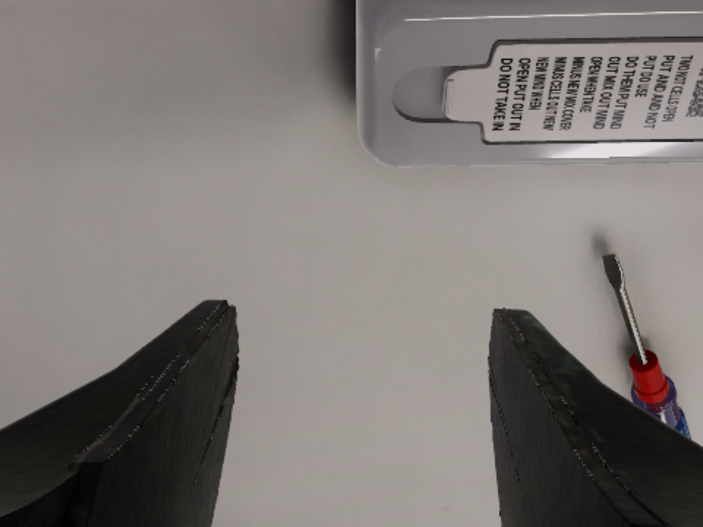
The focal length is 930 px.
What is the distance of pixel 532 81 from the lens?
18.2 cm

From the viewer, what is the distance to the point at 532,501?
113mm

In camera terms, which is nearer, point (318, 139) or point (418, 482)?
point (318, 139)

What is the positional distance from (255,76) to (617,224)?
0.102m

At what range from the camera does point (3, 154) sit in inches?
8.72

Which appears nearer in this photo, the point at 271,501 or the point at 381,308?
the point at 381,308

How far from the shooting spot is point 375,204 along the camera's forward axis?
0.235 meters

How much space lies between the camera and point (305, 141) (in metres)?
0.219

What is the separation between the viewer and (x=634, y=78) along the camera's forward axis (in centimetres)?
18.2

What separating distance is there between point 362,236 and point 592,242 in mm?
61

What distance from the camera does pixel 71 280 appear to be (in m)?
0.255

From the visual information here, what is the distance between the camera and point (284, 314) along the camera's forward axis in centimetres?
26.6

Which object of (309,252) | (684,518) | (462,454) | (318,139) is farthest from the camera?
(462,454)

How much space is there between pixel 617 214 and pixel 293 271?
0.284 feet

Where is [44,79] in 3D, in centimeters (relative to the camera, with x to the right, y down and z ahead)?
(-6.8, -4.1, 20.6)

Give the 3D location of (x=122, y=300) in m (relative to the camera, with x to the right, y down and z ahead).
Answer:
(-0.065, 0.011, 0.261)

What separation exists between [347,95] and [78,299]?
10.3 cm
